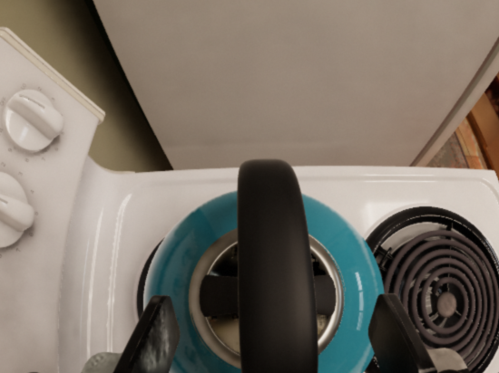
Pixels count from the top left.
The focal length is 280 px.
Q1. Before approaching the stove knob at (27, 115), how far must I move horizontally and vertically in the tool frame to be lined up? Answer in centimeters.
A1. left 16.8 centimeters / up 8.0 centimeters

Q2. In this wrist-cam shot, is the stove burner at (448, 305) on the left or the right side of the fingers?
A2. right

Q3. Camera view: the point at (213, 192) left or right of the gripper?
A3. left

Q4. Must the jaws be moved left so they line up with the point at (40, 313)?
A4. yes

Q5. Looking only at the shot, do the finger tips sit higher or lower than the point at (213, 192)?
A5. lower

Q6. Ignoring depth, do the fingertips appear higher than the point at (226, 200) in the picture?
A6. no

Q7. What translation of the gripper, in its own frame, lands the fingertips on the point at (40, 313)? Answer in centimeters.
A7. left 16.1 centimeters / down 5.1 centimeters / forward 2.4 centimeters

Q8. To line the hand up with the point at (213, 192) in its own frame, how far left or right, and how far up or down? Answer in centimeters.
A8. left 6.6 centimeters / down 3.3 centimeters

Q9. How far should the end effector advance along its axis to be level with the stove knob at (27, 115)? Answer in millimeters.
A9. roughly 70 millimeters

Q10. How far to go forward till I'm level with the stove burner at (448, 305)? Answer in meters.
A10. roughly 0.126 meters

